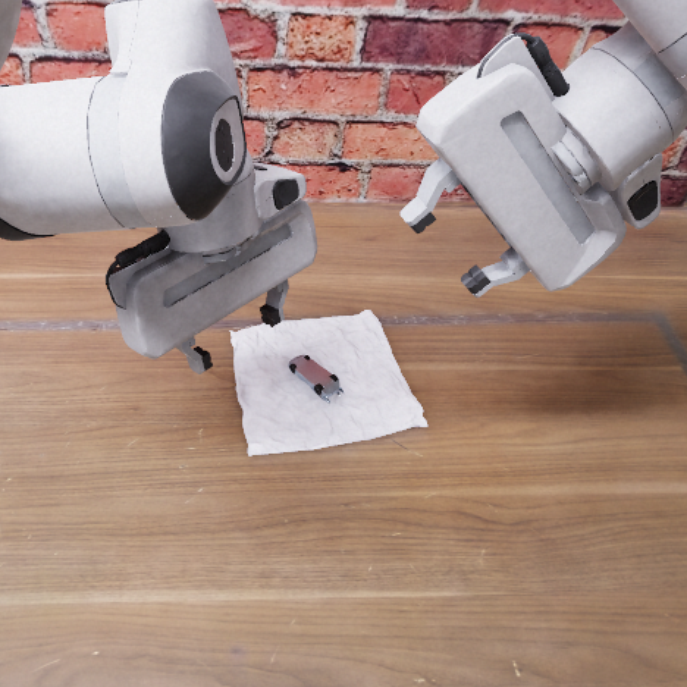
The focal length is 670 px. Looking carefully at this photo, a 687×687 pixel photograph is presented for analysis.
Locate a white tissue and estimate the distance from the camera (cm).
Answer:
(375, 372), 79.7 cm

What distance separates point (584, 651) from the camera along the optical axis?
595 mm

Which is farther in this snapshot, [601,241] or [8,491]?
[8,491]

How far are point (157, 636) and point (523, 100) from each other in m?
0.509

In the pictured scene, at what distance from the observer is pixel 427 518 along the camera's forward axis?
0.672 meters

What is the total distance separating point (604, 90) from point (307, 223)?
0.852 ft

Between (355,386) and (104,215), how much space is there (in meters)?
0.424

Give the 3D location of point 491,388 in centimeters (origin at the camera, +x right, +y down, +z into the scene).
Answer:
(17.4, 5.4, 80.4)

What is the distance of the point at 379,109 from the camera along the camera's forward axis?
950mm

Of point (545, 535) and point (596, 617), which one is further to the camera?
point (545, 535)

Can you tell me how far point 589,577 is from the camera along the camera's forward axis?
2.116ft

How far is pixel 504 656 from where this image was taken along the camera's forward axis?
1.914 ft

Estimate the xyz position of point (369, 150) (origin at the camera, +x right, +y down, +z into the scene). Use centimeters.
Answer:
(3.6, -28.3, 99.0)

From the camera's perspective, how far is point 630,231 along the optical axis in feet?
3.477

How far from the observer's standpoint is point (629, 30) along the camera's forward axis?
46.2 centimetres

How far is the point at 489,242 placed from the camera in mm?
1009

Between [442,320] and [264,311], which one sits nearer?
[264,311]

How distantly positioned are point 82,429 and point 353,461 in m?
0.296
